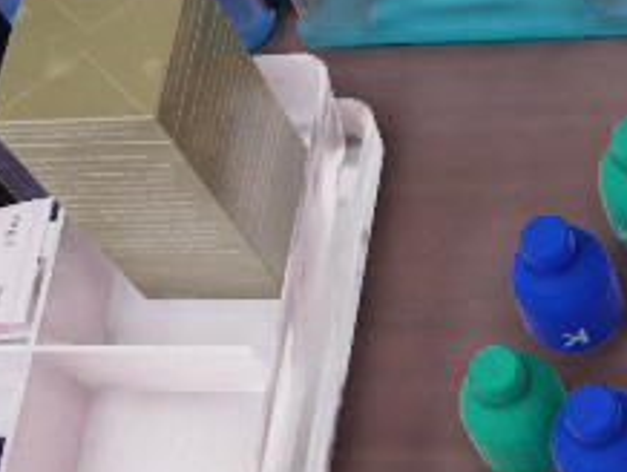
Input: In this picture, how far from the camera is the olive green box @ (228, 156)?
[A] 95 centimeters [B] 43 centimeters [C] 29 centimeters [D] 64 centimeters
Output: [B] 43 centimeters
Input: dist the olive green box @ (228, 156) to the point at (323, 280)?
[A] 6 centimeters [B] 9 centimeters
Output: [A] 6 centimeters
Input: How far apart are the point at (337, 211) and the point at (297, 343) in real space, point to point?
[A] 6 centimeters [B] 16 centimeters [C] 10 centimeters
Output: [A] 6 centimeters
